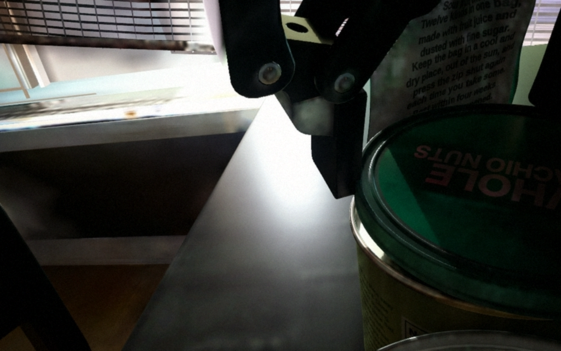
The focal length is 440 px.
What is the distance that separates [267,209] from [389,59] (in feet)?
0.45

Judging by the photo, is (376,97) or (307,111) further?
(376,97)

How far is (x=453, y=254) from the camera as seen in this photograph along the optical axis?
0.335 feet

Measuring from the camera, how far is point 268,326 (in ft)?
0.61

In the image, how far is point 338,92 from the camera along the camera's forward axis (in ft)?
0.33

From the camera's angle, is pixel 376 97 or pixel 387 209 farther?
pixel 376 97

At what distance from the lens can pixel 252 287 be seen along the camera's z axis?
0.683 ft

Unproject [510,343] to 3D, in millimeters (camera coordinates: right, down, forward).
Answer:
(49, 36, 92)

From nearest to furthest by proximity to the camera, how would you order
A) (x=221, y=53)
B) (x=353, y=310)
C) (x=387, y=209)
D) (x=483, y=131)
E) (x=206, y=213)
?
1. (x=221, y=53)
2. (x=387, y=209)
3. (x=483, y=131)
4. (x=353, y=310)
5. (x=206, y=213)

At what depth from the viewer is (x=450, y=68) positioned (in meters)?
0.17

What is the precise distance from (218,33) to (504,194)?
0.09m

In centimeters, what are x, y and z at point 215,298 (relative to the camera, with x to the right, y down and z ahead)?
(-3.1, 5.8, 20.5)

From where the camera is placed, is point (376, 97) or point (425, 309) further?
point (376, 97)

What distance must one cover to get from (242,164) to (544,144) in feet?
0.73

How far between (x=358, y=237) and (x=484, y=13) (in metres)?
0.11

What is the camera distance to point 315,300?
194 millimetres

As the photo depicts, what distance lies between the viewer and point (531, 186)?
118mm

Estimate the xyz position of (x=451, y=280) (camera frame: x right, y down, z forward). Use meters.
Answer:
(0.038, 0.024, 0.098)

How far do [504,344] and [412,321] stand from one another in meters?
0.03

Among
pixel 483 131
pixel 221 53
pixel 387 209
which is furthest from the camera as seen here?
pixel 483 131

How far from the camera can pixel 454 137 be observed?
142mm

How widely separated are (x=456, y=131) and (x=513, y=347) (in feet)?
0.24

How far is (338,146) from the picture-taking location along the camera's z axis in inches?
4.58
